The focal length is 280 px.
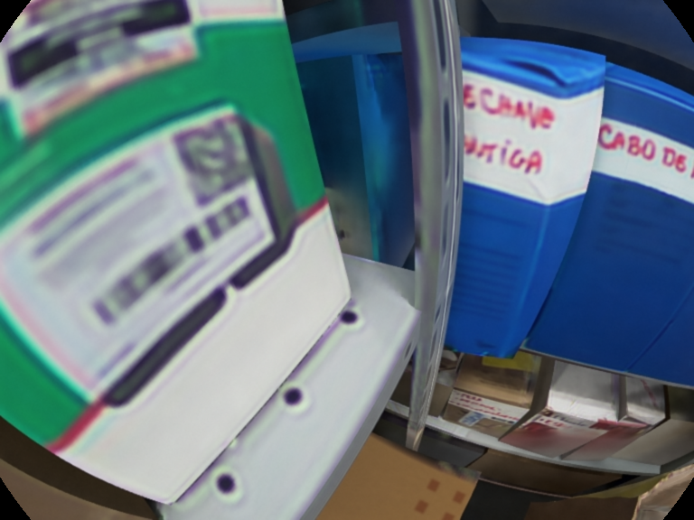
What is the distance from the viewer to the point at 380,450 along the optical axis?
0.666ft

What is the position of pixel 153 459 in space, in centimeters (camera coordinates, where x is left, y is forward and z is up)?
(6.7, 6.3, -6.9)

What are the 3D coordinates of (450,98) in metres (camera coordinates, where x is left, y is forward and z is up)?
(-0.037, 0.084, 0.057)

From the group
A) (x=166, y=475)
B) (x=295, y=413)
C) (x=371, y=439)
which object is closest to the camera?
(x=166, y=475)

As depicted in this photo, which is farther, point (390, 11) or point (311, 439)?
point (390, 11)

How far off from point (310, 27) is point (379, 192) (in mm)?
155

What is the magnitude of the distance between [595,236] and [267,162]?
0.206 m

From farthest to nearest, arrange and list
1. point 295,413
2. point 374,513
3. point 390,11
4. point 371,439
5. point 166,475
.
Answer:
point 371,439
point 374,513
point 390,11
point 295,413
point 166,475

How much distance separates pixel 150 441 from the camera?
6.3 centimetres

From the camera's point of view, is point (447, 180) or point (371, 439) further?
point (371, 439)

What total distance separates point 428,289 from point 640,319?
21.7cm

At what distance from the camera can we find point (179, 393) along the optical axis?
73 mm

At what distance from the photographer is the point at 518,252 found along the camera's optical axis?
169 millimetres

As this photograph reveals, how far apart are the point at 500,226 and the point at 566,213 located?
47 mm

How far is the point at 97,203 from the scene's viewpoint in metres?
0.046

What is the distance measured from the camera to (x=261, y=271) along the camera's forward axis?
9.6cm

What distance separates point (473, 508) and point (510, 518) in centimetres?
15.0

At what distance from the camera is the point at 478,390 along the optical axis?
0.379 metres

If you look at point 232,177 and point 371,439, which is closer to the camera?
point 232,177

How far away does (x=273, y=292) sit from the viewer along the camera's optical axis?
0.338ft

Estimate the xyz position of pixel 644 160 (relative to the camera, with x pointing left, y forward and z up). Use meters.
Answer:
(-0.178, 0.093, 0.060)

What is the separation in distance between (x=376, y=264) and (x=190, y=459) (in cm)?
14.5

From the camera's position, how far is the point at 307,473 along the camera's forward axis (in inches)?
3.34
